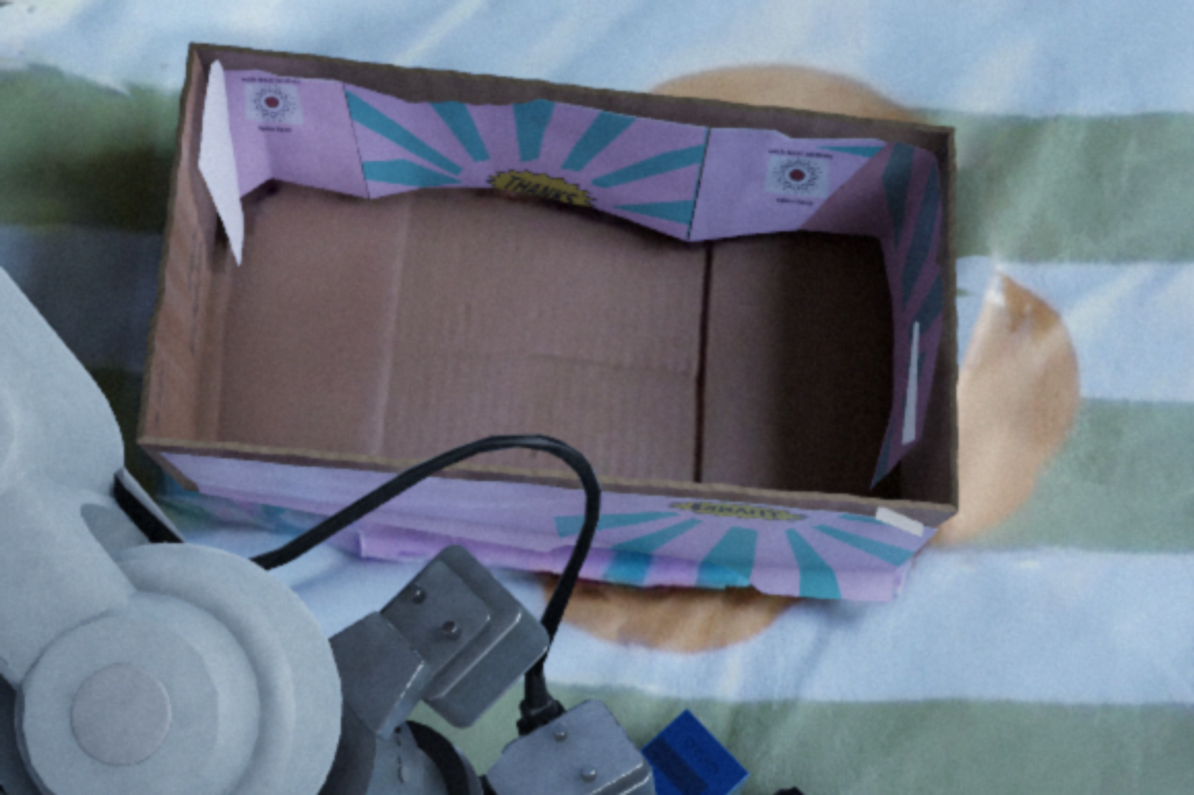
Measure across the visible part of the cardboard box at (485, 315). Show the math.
Real size ≈ 33.3 cm
Opposite edges: (157, 277), (958, 371)
Apparent size = √((958 − 157)² + (371 − 277)²) = 806 px
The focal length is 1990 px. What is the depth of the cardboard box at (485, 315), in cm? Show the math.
Distance = focal length × real size / apparent size = 1990 × 33.3 / 806 = 82.2 cm
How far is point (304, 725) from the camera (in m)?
0.538
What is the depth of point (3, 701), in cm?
53.5
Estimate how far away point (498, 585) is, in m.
0.615
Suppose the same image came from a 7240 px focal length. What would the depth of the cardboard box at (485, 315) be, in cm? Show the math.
Distance = focal length × real size / apparent size = 7240 × 33.3 / 806 = 299.1 cm
